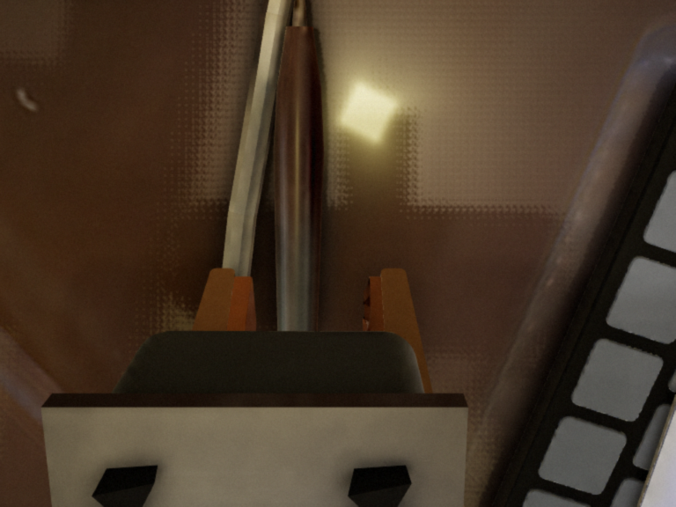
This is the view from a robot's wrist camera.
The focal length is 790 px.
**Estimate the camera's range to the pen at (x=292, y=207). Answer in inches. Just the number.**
6.5

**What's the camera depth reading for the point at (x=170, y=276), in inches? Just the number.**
7.2

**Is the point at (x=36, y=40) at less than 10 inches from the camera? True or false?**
true

